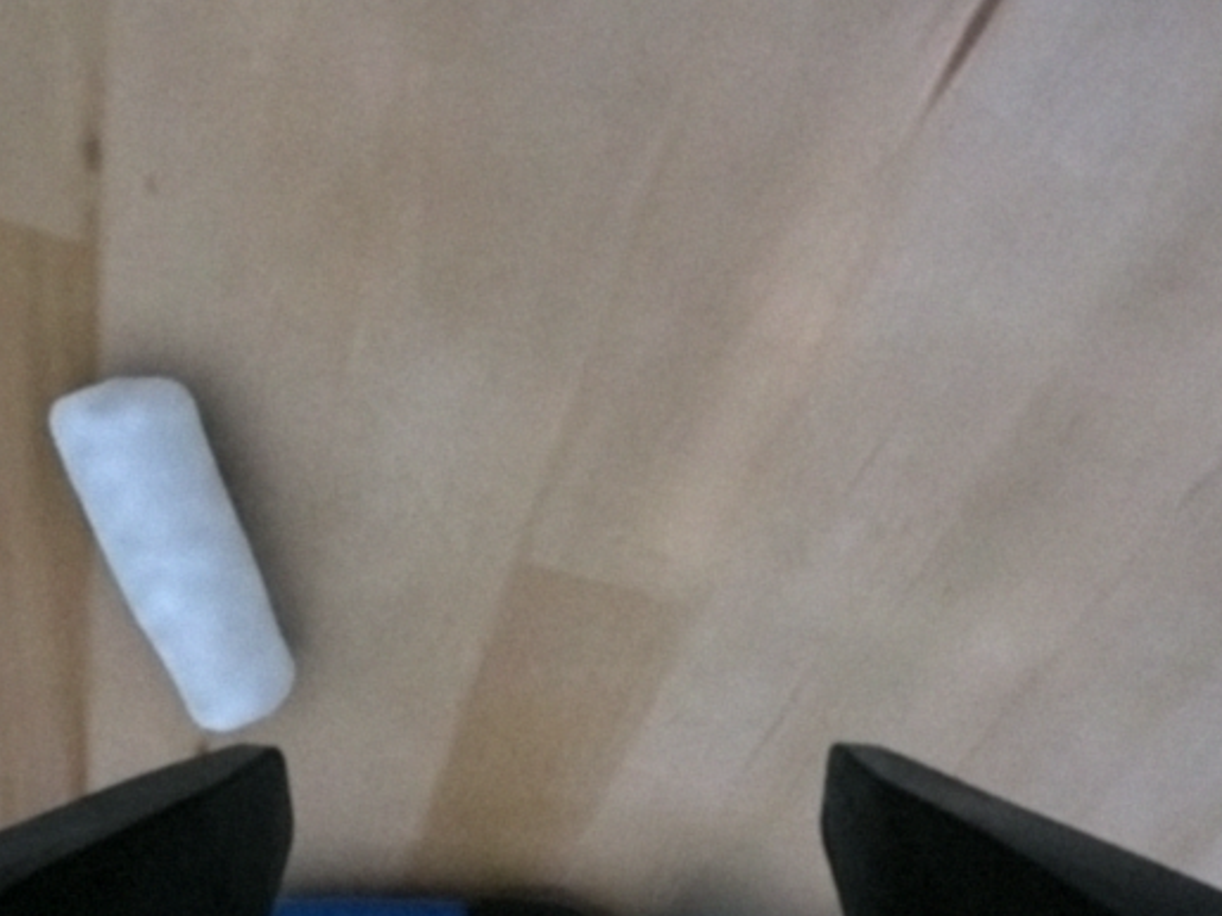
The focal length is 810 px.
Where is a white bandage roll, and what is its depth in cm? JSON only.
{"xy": [198, 539], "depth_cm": 15.8}
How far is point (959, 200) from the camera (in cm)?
15.1
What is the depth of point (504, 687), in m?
0.212
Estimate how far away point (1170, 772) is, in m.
0.239
